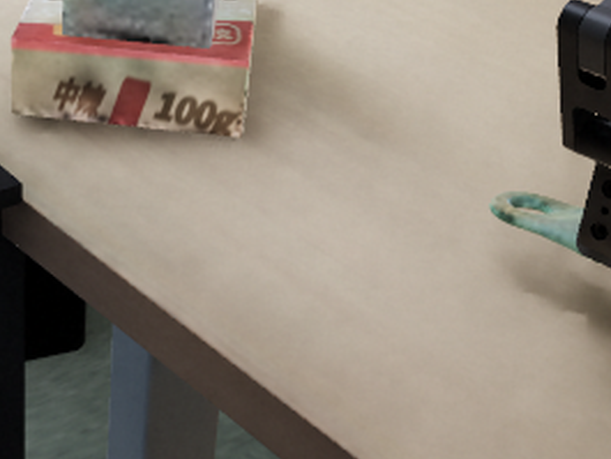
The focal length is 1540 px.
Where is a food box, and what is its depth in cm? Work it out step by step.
Pixel: (81, 77)
Edges: (11, 36), (251, 61)
Size in pixels = sqrt((251 - 11)^2 + (61 - 36)^2) = 241 px
Actual size: about 10.1 cm
Distance = focal length * actual size / size in pixels = 1540 * 10.1 / 241 = 64.5 cm
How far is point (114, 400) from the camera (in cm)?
123.1
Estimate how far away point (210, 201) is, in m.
0.62
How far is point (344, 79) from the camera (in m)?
0.71
